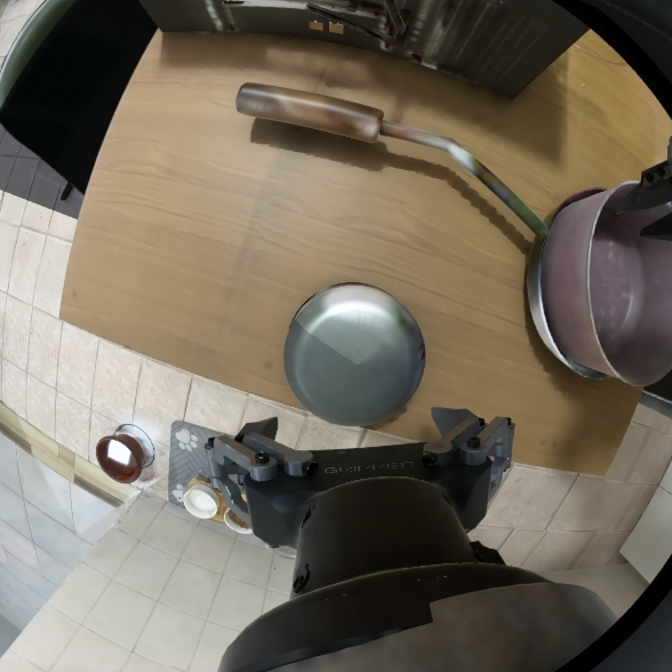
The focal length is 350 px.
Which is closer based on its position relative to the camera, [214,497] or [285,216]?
[285,216]

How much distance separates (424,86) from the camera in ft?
0.92

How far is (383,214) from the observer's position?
0.30m

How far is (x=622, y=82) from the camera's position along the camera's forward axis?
268mm

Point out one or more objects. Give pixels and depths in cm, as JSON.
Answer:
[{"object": "white pet bowl", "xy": [198, 502], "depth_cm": 108.7}, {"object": "round metal container", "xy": [376, 357], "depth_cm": 26.0}, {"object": "pan", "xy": [320, 108], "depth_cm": 23.7}, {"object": "brown clay water bowl", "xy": [124, 458], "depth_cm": 103.7}]

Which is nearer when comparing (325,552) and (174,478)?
(325,552)

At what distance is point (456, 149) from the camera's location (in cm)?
25.1

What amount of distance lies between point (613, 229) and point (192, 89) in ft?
1.59

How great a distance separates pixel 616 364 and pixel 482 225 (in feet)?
0.68

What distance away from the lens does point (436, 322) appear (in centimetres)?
31.8

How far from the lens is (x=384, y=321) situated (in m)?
0.26

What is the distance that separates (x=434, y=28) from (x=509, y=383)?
353 mm

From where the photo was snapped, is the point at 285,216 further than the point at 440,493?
Yes

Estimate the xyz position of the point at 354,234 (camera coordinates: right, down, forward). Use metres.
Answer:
(0.017, -0.091, 0.304)

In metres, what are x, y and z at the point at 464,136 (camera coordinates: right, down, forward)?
(0.130, -0.197, 0.289)

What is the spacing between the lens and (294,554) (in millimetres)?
1028

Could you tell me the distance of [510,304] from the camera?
31.6cm

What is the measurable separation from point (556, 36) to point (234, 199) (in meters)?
0.32
